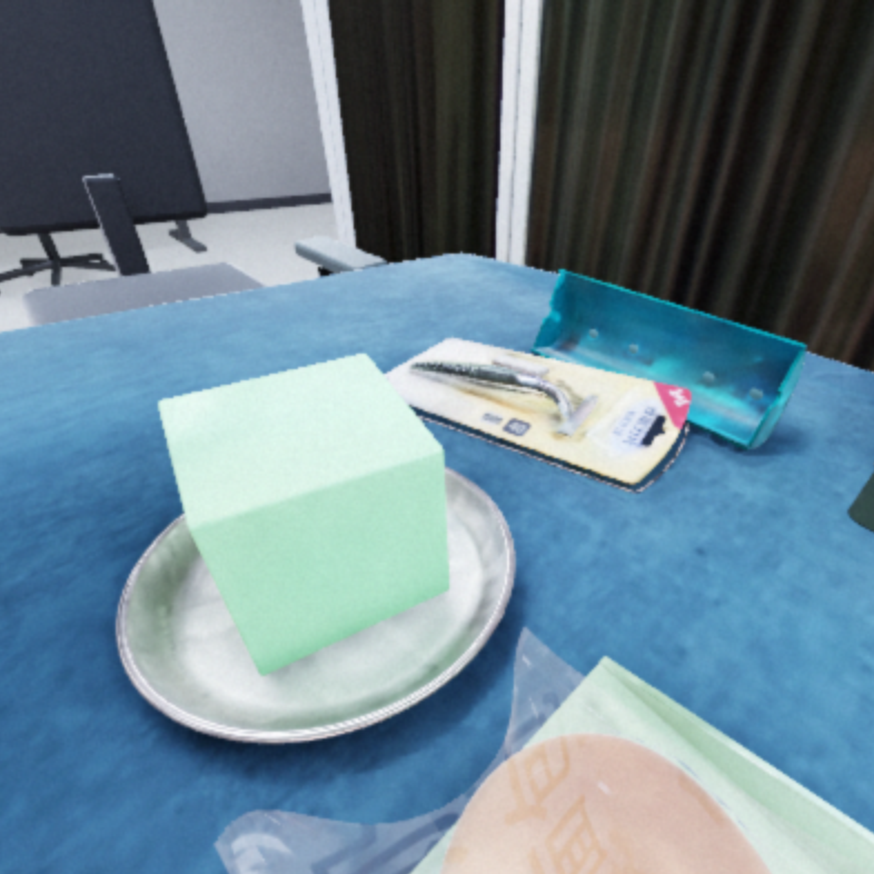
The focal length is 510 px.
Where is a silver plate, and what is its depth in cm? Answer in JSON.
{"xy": [165, 626], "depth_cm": 17.8}
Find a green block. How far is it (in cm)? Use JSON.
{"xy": [299, 501], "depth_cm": 13.5}
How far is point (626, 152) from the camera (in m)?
0.510
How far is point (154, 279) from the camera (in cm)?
112.4
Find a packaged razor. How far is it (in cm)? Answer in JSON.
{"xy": [437, 383], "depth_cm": 32.5}
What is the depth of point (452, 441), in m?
0.286
